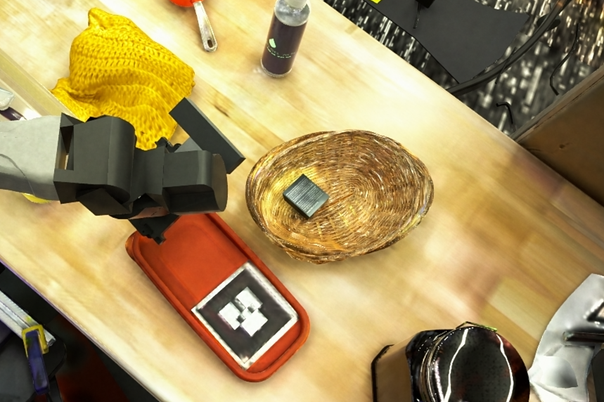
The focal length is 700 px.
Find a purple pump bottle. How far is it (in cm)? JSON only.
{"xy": [279, 65], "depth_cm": 98.7}
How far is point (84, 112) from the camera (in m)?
0.929
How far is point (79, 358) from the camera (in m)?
1.748
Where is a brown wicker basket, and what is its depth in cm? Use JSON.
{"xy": [274, 201], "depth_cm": 90.4}
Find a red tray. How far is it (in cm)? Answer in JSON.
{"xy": [221, 303], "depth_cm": 85.7}
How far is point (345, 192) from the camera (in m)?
0.958
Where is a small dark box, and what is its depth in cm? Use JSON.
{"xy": [297, 192], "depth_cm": 90.5}
